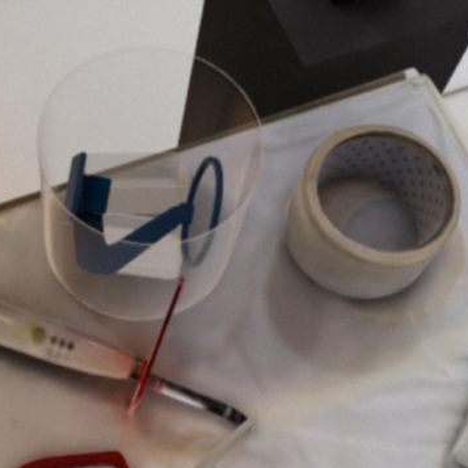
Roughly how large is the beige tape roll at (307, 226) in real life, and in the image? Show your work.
Physical span ≈ 10.4 cm
Edges: (333, 291), (412, 132)
Span in pixels = √((412 − 333)² + (291 − 132)²) = 178 px
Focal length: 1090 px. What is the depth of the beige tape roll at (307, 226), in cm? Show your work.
Depth = focal length × physical span / span in pixels = 1090 × 10.4 / 178 = 63.7 cm
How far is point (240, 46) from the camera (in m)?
0.820
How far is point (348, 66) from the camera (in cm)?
74.4
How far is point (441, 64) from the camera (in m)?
0.795
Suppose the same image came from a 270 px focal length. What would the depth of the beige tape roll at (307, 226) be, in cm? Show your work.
Depth = focal length × physical span / span in pixels = 270 × 10.4 / 178 = 15.8 cm
